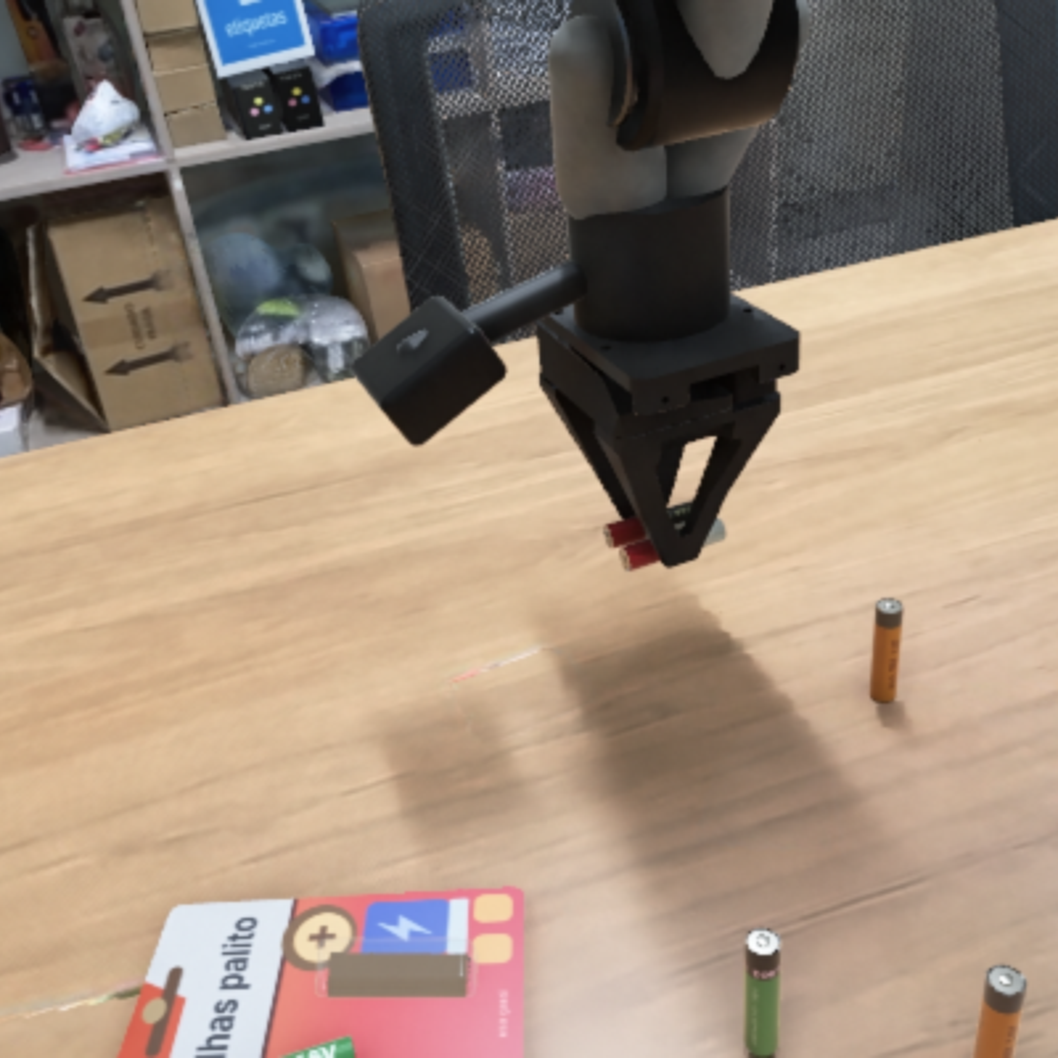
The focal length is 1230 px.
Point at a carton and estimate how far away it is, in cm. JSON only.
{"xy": [144, 329], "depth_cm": 220.5}
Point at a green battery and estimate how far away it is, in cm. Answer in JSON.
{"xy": [765, 966], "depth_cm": 33.1}
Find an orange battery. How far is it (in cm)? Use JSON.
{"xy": [1003, 987], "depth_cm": 31.5}
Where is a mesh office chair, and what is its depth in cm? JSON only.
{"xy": [1046, 146], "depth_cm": 93.6}
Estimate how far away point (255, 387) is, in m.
2.34
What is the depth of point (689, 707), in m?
0.48
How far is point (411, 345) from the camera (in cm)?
41.3
